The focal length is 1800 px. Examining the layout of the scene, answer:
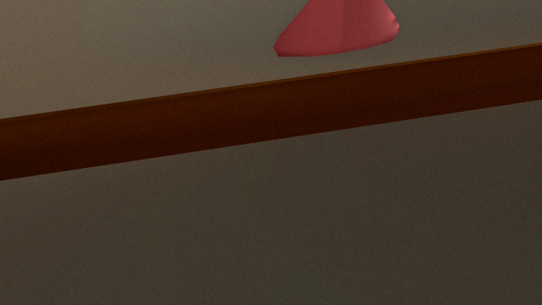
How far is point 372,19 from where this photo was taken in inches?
19.61

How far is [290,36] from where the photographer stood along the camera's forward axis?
1.627ft

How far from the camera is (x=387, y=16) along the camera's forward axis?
50.0cm

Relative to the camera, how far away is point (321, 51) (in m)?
0.498

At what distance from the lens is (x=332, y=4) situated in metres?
0.494

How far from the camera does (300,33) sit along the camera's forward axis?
1.626 feet

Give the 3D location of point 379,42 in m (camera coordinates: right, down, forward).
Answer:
(0.030, -0.031, 0.503)

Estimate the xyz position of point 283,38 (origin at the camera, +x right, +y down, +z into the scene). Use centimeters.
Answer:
(0.3, -3.1, 49.6)

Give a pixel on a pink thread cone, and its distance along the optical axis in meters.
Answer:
(344, 21), 0.496 meters

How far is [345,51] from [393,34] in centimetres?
1.5

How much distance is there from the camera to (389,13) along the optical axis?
1.641 ft

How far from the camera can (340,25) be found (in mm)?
496
